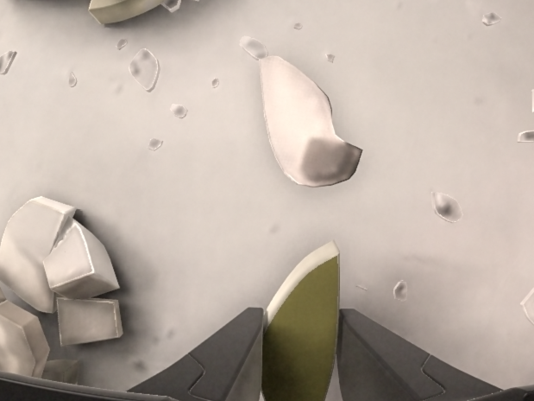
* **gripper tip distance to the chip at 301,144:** 50 millimeters
